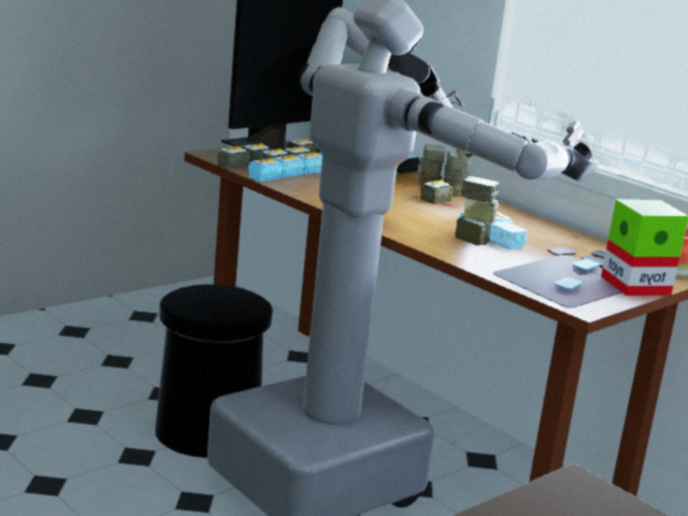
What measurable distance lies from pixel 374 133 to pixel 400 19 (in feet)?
0.99

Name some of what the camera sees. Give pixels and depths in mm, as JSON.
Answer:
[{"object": "blue case", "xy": [291, 162], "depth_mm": 3709}, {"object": "black cylinder", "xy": [225, 360], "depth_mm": 3396}, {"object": "small olive case", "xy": [471, 185], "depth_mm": 3202}]

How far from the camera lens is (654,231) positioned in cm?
289.8

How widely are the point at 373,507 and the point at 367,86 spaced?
1.19m

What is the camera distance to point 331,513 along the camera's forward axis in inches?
120.61

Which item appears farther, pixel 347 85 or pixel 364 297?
pixel 364 297

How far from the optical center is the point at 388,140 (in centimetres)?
289.5

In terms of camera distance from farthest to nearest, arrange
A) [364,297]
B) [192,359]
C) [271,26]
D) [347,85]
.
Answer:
[271,26] > [192,359] > [364,297] > [347,85]

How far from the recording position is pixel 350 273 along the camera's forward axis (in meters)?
3.05

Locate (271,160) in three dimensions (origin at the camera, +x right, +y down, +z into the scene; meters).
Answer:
(-0.237, -0.318, 3.663)

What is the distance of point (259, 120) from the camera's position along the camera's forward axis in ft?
12.83

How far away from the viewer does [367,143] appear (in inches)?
112.81

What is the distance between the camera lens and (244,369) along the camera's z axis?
3.44m

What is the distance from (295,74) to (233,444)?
4.660 feet

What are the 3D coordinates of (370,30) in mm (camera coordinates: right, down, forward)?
(68, -590, 2901)

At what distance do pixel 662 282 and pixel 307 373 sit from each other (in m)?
1.02

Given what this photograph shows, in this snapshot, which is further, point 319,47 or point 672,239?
point 319,47

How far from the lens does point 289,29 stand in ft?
12.72
